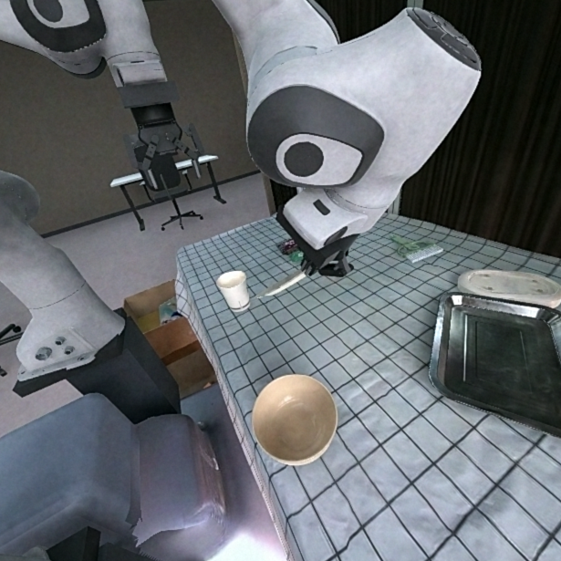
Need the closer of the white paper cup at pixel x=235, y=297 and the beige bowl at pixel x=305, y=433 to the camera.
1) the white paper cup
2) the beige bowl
2

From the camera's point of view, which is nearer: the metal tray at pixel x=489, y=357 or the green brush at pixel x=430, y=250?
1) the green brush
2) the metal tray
2

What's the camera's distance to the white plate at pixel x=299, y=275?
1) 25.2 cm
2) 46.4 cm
2

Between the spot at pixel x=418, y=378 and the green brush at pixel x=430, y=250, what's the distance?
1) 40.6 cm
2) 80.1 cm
1

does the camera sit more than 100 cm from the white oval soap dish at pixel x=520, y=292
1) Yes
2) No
2

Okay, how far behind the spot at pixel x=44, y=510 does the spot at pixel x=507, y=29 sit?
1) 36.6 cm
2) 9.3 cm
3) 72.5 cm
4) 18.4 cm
4

